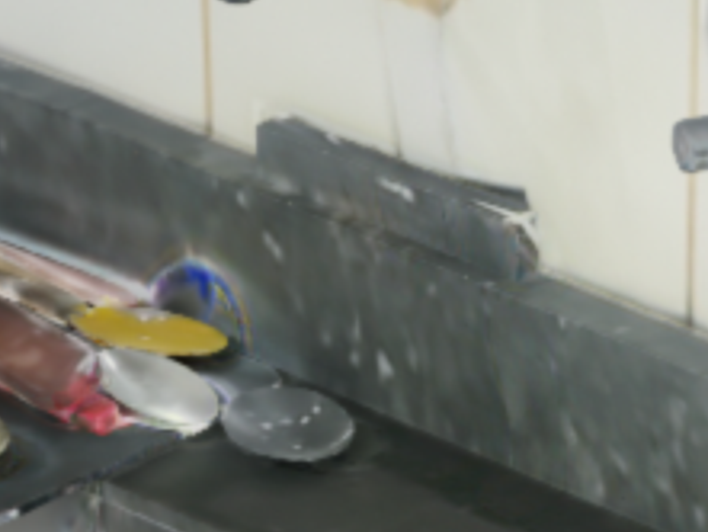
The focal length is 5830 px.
viewer distance to the black rectangular block located at [405, 184] (m)	2.2
point [78, 360] z distance from camera (m)	2.2
point [222, 399] camera depth (m)	2.2
point [530, 216] depth (m)	2.2
